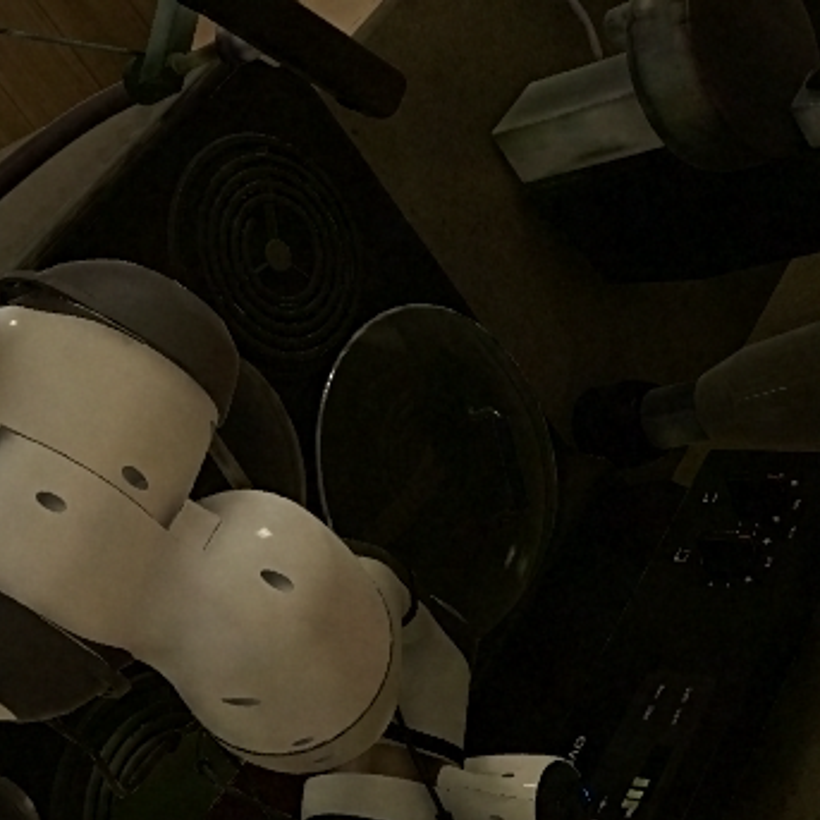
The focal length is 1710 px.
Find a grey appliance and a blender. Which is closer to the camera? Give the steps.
Grey appliance: pixel (711, 151), depth ≈ 158.2 cm
Blender: pixel (598, 414), depth ≈ 176.2 cm
Comparison: 158.2 < 176.2
Answer: grey appliance
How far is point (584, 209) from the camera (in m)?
1.771
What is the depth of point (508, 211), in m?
1.781
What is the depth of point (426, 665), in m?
1.058
